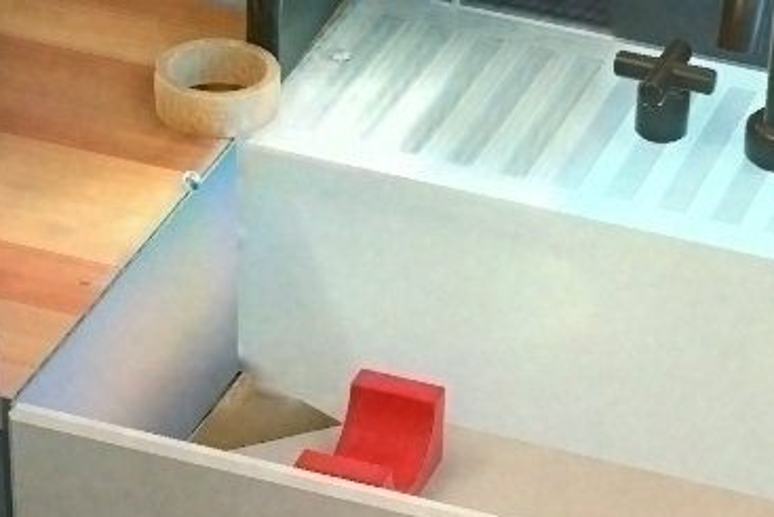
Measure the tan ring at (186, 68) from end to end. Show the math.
Real size ≈ 4.1 cm
Edges: (154, 87), (280, 87)
Size in pixels = 280 − 154 = 126 px
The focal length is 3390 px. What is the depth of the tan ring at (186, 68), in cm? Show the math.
Distance from the camera = focal length × real size / size in pixels = 3390 × 4.1 / 126 = 110.3 cm
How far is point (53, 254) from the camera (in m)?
1.043
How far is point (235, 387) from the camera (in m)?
1.152
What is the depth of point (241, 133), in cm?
110.8
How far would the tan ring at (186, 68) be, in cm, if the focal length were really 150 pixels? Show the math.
Distance from the camera = focal length × real size / size in pixels = 150 × 4.1 / 126 = 4.9 cm
